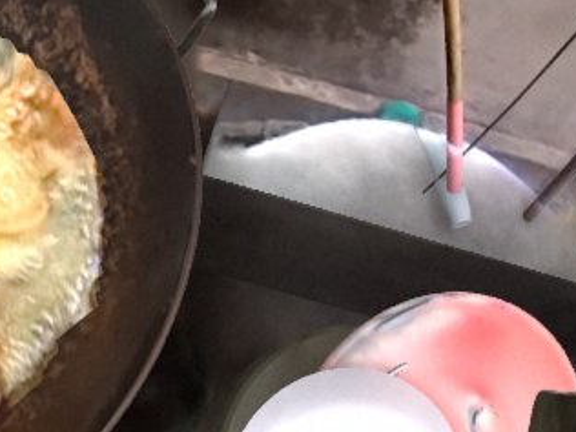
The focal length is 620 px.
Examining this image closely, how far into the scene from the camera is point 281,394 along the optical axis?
566 millimetres

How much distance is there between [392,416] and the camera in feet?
1.853

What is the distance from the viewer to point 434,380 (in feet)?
2.014

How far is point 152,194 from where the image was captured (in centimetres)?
47.4

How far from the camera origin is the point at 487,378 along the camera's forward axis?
622 millimetres

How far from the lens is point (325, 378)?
578 mm

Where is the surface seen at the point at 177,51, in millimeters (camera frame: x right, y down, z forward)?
(-88, -134, 488)

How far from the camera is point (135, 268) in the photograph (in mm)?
453

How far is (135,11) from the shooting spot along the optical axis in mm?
506

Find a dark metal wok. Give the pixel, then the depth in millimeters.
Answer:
(81, 66), 534 millimeters
